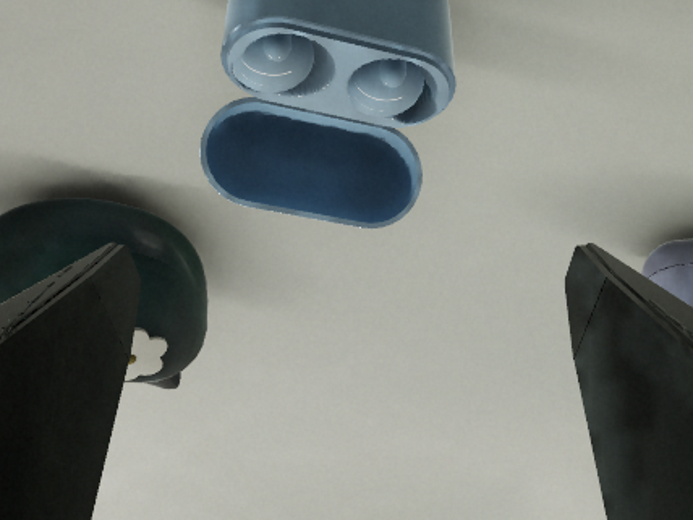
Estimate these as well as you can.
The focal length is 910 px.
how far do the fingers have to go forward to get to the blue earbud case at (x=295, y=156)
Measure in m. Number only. 0.043
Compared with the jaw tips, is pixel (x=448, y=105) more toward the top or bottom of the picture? top
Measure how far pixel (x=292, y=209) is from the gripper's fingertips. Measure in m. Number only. 0.040
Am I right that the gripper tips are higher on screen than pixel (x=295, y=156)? no
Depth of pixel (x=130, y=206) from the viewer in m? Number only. 0.259
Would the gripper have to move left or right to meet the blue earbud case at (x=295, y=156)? left
